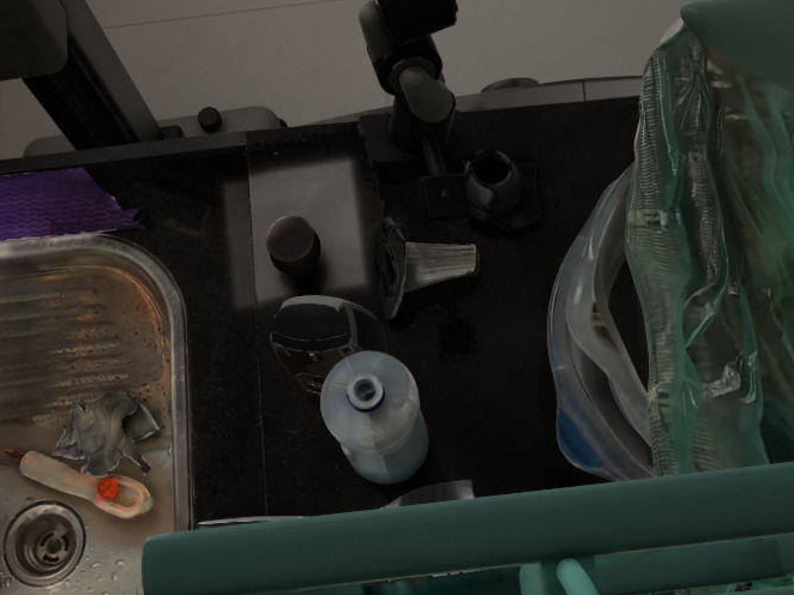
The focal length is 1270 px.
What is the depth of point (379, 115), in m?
1.21
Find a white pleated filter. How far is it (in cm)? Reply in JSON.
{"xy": [440, 265], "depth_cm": 132.5}
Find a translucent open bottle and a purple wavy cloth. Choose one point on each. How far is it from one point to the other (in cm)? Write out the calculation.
Translucent open bottle: at (372, 436), depth ≈ 109.1 cm
Purple wavy cloth: at (37, 208), depth ≈ 143.0 cm
Offset in the image plane ≈ 43.3 cm
Depth offset = 143.0 - 109.1 = 33.9 cm
Distance = sqrt(offset in the image plane^2 + depth offset^2) = sqrt(43.3^2 + 33.9^2) = 55.0 cm
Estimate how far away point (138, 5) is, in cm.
261.6
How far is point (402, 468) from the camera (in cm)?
123.5
